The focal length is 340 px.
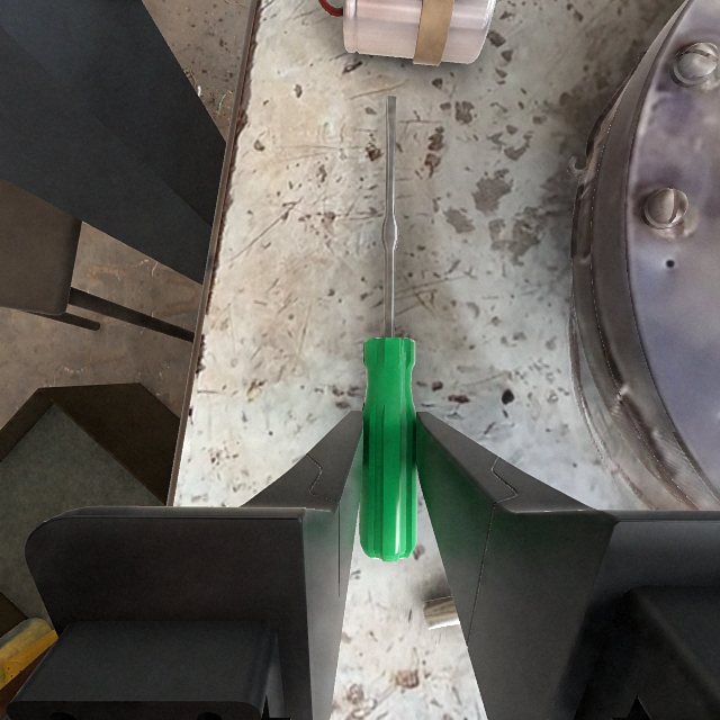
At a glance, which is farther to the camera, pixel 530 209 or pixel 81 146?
pixel 81 146

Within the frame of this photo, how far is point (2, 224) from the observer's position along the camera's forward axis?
477 millimetres

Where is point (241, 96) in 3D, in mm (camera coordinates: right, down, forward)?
(-47, -104, 132)

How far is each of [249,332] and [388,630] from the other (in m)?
0.124

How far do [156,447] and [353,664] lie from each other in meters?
0.814

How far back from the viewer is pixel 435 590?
12.6 cm

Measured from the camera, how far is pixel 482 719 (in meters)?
0.124

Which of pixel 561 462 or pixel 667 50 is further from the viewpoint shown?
pixel 561 462

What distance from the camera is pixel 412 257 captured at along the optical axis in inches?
5.11

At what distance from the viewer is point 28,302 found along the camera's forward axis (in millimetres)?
473

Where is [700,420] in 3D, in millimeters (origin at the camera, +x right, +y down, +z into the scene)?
(74, 13, 74)

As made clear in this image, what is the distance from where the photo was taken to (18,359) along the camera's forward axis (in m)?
0.976

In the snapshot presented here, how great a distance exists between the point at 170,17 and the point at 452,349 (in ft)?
4.837

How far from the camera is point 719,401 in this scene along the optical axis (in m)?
0.073

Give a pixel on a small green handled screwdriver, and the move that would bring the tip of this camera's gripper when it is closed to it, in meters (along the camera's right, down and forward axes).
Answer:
(383,528), offset (-0.001, 0.027, -0.012)

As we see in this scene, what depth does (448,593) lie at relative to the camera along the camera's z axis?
126 millimetres

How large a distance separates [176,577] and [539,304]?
13.6 cm

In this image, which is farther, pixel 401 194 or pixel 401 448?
pixel 401 194
